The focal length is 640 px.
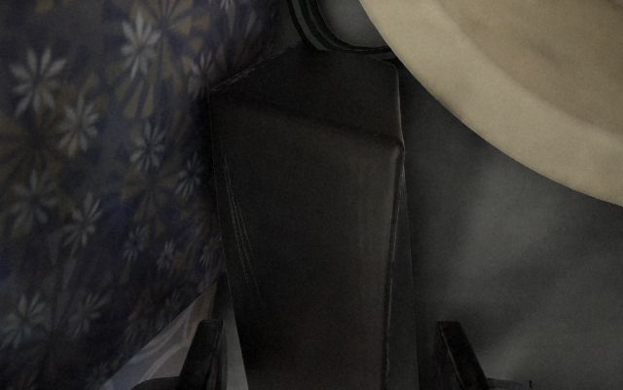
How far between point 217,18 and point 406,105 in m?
0.058

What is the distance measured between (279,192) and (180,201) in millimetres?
33

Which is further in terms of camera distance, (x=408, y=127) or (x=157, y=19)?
(x=408, y=127)

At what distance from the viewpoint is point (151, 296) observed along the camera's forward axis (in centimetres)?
16.6

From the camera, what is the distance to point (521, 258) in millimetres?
181

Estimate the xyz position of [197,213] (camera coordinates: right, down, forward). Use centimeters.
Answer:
(-3.1, 0.5, 17.4)

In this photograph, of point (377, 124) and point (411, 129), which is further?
point (411, 129)

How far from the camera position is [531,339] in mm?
189

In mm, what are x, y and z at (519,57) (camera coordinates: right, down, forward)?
(43, -29, 133)

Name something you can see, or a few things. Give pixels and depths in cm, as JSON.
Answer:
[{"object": "black cable", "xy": [304, 21], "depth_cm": 16.8}, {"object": "black box", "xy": [288, 206], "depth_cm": 14.2}]

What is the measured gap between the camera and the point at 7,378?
0.398 feet

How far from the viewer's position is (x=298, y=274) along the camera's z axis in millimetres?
150

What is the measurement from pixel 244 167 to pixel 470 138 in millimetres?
65

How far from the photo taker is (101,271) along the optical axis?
0.139 metres

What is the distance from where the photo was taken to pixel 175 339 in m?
0.210

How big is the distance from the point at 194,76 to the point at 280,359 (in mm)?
78

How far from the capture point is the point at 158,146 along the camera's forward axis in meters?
0.143
